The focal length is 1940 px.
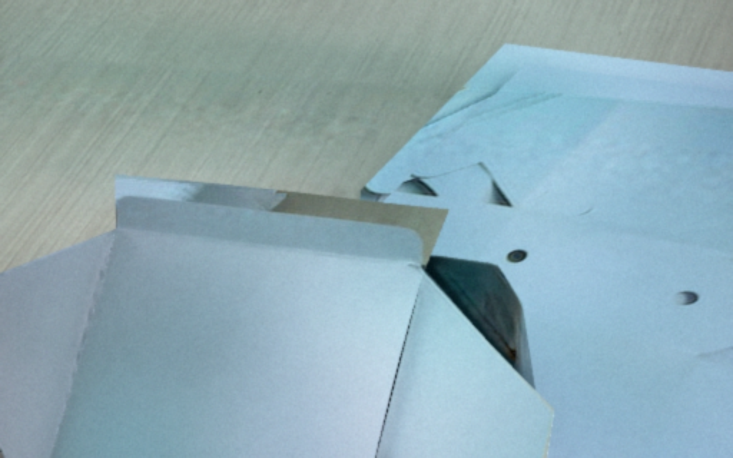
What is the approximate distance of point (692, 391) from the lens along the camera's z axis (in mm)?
798

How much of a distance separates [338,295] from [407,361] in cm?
3.8

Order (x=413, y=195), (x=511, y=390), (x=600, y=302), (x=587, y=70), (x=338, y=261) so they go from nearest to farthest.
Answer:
(x=511, y=390) → (x=338, y=261) → (x=600, y=302) → (x=413, y=195) → (x=587, y=70)

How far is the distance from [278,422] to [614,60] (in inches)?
15.85

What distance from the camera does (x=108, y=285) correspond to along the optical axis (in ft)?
2.488

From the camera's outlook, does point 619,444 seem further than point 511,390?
Yes

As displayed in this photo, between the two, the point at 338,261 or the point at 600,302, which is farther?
the point at 600,302

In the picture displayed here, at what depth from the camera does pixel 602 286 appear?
858 millimetres

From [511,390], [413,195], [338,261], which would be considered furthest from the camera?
[413,195]

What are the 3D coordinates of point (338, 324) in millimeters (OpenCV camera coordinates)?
(-10, 35, 719)

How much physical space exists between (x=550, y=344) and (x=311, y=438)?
0.578ft

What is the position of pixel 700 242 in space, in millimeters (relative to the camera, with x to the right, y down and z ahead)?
(151, 6, 876)

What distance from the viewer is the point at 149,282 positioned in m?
0.754

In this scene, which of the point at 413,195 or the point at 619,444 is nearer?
the point at 619,444

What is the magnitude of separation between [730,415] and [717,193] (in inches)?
6.03

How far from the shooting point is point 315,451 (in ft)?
2.249

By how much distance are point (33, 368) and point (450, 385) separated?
15.7cm

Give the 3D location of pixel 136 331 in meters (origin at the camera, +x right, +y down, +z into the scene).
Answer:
(-0.087, 0.039, 0.737)

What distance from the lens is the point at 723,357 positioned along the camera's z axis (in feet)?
2.665

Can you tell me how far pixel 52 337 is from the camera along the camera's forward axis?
73.7 cm

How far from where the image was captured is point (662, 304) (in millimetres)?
844

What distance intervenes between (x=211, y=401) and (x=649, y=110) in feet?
1.156

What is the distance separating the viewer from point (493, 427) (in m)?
0.672
